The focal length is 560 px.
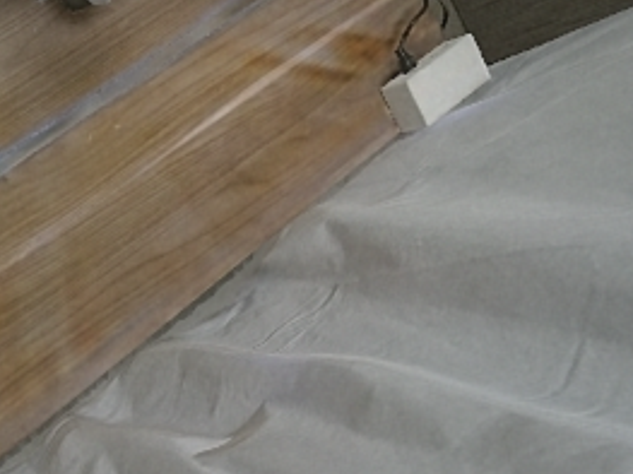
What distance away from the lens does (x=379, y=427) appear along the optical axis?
0.368m

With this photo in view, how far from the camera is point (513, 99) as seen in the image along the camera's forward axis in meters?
0.785

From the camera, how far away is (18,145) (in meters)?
0.542

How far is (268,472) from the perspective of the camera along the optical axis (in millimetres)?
368

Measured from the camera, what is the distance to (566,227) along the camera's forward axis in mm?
485

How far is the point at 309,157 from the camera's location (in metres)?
0.795

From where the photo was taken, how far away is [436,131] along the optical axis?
834 mm

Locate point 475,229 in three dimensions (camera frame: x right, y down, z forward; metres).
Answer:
(0.105, -0.006, 0.530)

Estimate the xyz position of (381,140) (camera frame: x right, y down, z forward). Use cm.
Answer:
(6.3, -13.6, 87.4)

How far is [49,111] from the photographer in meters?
0.565

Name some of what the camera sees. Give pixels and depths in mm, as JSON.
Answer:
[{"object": "white power box", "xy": [446, 68], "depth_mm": 880}]
